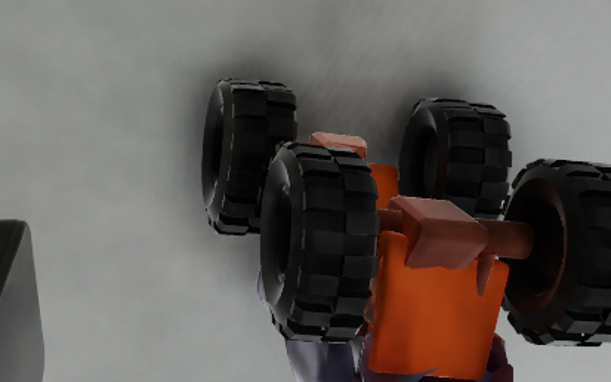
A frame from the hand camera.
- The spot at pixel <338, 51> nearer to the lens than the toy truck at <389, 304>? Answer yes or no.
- no
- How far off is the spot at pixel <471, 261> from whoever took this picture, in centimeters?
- 14.6 centimeters
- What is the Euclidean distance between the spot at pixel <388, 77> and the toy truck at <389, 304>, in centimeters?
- 6.3 centimeters
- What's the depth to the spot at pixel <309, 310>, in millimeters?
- 130 millimeters
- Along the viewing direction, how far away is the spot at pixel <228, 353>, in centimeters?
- 21.2 centimeters
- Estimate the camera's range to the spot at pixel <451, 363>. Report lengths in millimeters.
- 150 millimeters
